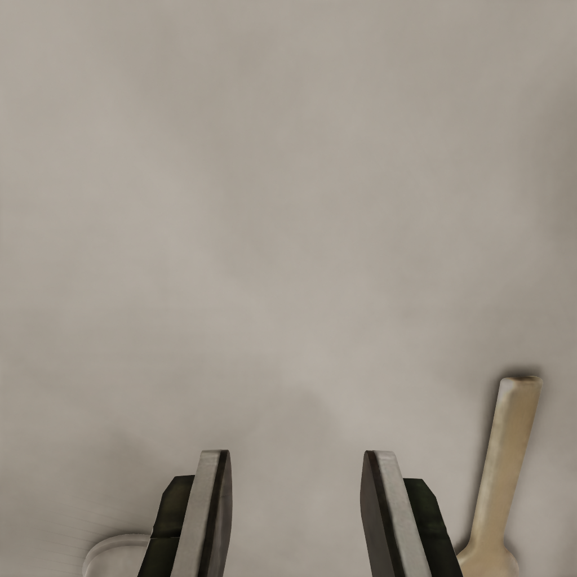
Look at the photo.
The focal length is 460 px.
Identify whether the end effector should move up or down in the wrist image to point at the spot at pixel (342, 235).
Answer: The answer is up.
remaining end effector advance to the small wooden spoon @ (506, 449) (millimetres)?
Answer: 38 mm.
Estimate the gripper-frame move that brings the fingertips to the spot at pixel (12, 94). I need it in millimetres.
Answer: About 71 mm to the left, 86 mm up and 42 mm forward.
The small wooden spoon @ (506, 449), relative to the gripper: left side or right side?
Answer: Right, that's it.
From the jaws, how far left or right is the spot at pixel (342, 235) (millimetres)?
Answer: It's 14 mm to the right.
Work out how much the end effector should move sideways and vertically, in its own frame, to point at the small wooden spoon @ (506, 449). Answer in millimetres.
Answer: In the gripper's frame, pointing the fingers straight at the small wooden spoon @ (506, 449) calls for a shift of 74 mm to the right and 29 mm down.
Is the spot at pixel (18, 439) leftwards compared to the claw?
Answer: yes
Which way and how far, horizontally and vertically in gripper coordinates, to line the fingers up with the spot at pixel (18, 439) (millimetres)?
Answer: To center the spot at pixel (18, 439) on the tool axis, the gripper moves 98 mm to the left and 28 mm down.
